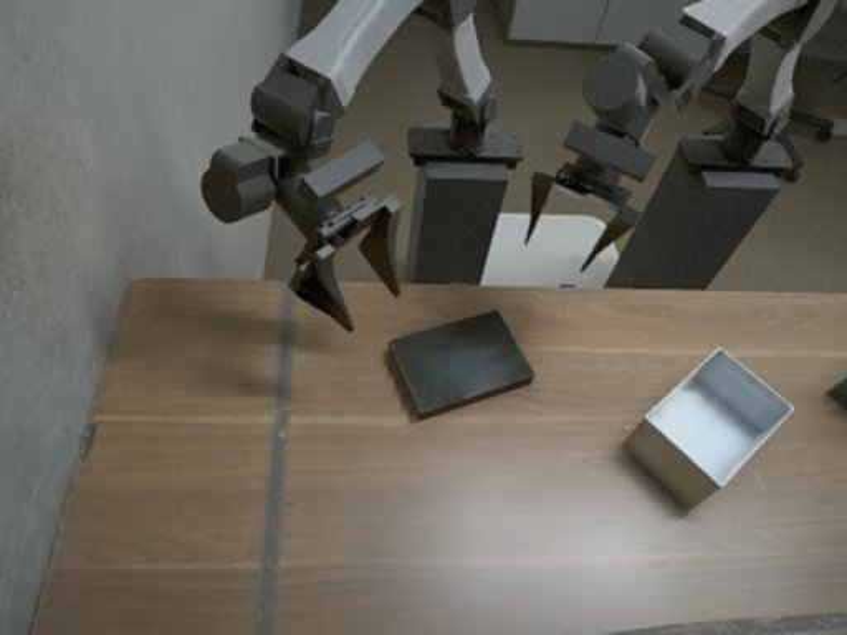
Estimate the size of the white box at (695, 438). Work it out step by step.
True size ≈ 18.0 cm
Endpoints: (658, 478), (755, 376)
Size in pixels = √((755 − 658)² + (478 − 376)²) = 141 px
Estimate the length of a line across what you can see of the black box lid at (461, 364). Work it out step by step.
True size ≈ 11.6 cm
Endpoints: (448, 324), (474, 403)
Size in pixels = √((474 − 448)² + (403 − 324)²) = 83 px
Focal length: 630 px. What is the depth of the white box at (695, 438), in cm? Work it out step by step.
Distance from the camera = focal length × true size ÷ size in pixels = 630 × 18.0 ÷ 141 = 80.4 cm
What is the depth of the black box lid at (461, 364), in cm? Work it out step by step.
Distance from the camera = focal length × true size ÷ size in pixels = 630 × 11.6 ÷ 83 = 88.0 cm
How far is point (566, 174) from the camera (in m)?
0.703
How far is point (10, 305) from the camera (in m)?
0.599
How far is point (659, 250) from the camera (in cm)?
129.8
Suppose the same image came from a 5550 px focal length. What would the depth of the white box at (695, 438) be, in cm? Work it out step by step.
Distance from the camera = focal length × true size ÷ size in pixels = 5550 × 18.0 ÷ 141 = 708.5 cm
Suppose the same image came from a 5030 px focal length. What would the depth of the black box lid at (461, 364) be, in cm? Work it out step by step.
Distance from the camera = focal length × true size ÷ size in pixels = 5030 × 11.6 ÷ 83 = 703.0 cm
